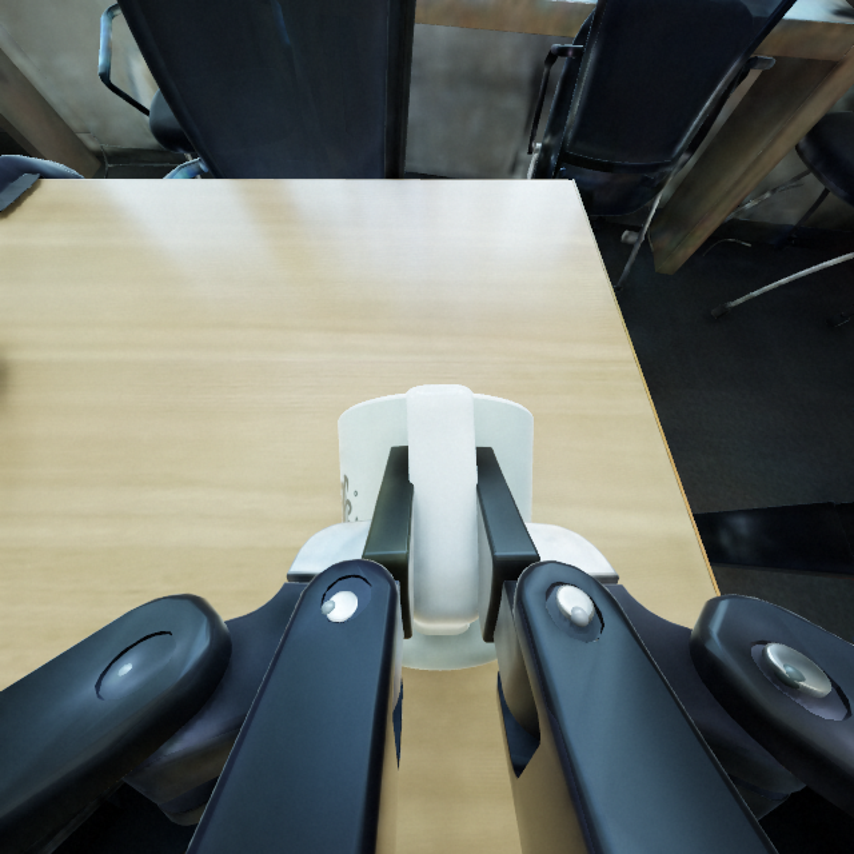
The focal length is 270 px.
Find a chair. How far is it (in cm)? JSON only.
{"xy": [626, 135], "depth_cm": 78.5}
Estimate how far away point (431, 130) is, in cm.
125.1
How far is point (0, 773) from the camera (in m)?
0.02
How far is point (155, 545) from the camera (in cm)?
16.6
